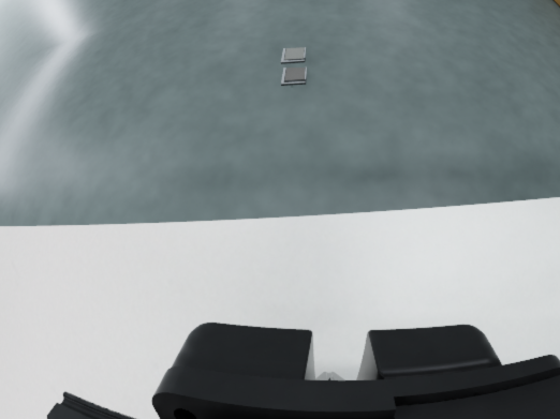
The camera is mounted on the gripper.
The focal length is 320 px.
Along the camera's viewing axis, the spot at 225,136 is 48.5 inches out.
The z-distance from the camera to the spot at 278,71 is 53.2 inches.
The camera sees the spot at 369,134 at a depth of 45.3 inches.
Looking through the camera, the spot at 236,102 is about 51.3 inches away.
